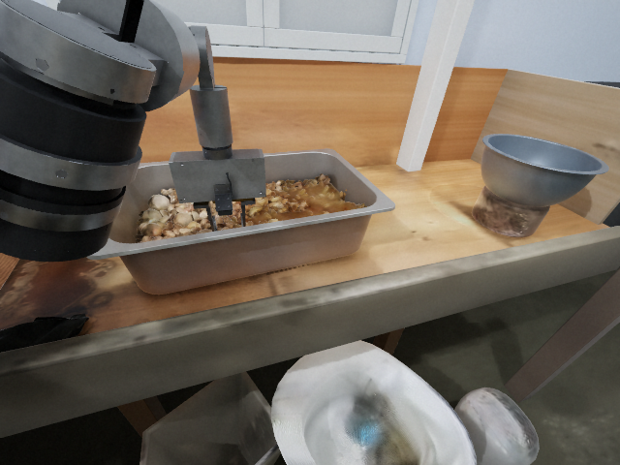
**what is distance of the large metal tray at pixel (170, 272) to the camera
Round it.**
I'd estimate 49 centimeters.

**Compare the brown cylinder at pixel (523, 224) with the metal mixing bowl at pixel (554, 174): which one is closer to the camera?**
Looks like the metal mixing bowl.

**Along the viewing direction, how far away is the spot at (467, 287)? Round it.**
Maybe 61 centimeters.

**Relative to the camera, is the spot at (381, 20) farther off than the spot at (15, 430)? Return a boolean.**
True

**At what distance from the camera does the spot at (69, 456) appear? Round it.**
Its depth is about 97 centimeters.

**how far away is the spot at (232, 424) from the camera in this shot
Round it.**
90 centimeters, roughly.

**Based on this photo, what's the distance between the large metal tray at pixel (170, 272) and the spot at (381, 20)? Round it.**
They're about 85 centimeters apart.

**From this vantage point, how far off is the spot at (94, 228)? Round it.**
Depth: 20 centimeters.

